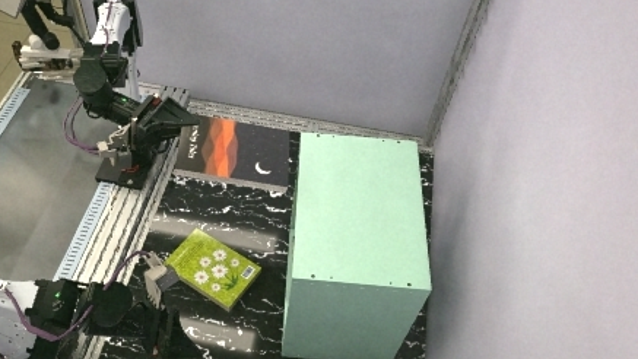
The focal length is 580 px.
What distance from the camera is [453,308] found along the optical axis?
1.167m

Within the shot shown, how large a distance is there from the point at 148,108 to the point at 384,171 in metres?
0.473

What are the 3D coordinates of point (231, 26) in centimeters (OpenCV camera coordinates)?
(-24.0, -40.9, 156.4)

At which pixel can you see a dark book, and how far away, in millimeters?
[253,148], 1101 millimeters

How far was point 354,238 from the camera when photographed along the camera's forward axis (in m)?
1.050

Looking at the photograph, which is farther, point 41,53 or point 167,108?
point 41,53

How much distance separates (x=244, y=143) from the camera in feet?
3.612

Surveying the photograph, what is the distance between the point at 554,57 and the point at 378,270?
42.7 centimetres

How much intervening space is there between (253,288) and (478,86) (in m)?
0.689

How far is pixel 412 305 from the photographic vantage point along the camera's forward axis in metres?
1.047

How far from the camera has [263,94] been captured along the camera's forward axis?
5.680 feet

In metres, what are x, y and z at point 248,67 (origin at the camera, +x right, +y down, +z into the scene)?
(-0.205, -0.318, 1.663)

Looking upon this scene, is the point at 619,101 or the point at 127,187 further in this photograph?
the point at 127,187

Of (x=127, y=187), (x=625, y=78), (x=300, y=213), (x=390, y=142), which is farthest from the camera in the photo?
(x=127, y=187)

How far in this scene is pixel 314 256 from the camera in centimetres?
101.7

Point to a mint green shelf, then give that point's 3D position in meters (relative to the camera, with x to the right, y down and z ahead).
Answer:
[375, 202], at (0.104, 0.044, 1.109)

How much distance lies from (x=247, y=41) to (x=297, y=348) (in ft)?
2.763

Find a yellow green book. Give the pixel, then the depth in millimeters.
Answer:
(206,267), 1349 millimeters

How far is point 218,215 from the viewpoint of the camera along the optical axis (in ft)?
4.846

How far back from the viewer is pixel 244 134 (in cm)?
111.4
